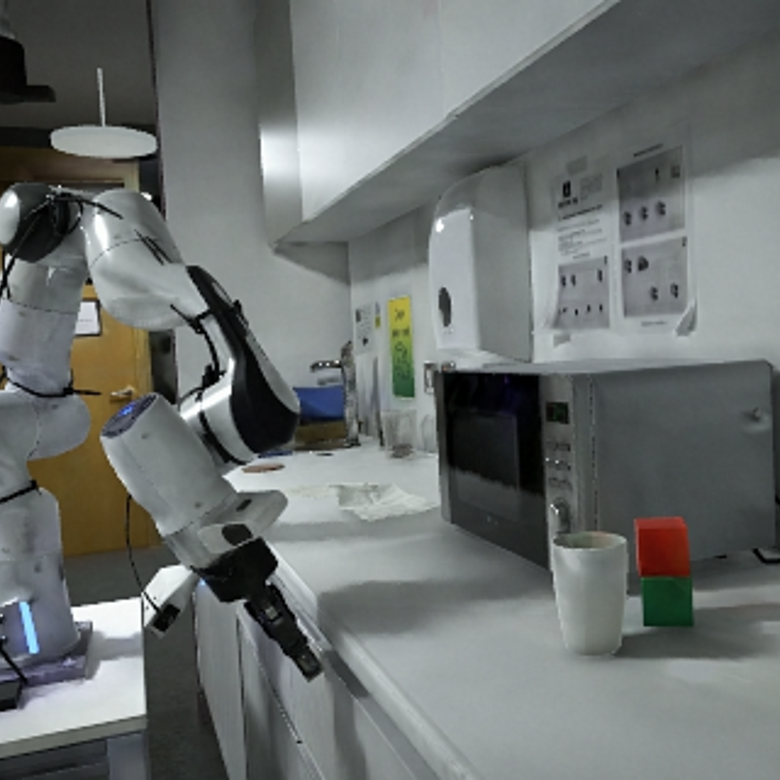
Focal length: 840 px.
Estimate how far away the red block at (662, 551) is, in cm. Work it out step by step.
True size ~ 5.7 cm
Opposite edges: (661, 519), (664, 577)
Size in the image = sqrt((664 - 661)**2 + (577 - 519)**2) = 58 px
Depth = focal length * true size / size in the image = 840 * 5.7 / 58 = 82.6 cm
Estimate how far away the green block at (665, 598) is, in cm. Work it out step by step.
True size ~ 4.9 cm
Opposite edges: (641, 599), (692, 597)
Size in the image = sqrt((692 - 641)**2 + (599 - 597)**2) = 51 px
Depth = focal length * true size / size in the image = 840 * 4.9 / 51 = 80.7 cm
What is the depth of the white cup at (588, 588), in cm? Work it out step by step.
True size ~ 11.8 cm
Opposite edges: (588, 531), (588, 655)
Size in the image = 655 - 531 = 124 px
Depth = focal length * true size / size in the image = 840 * 11.8 / 124 = 79.9 cm
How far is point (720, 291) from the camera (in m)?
1.170
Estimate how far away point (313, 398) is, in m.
2.813
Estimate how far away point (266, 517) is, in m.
0.864
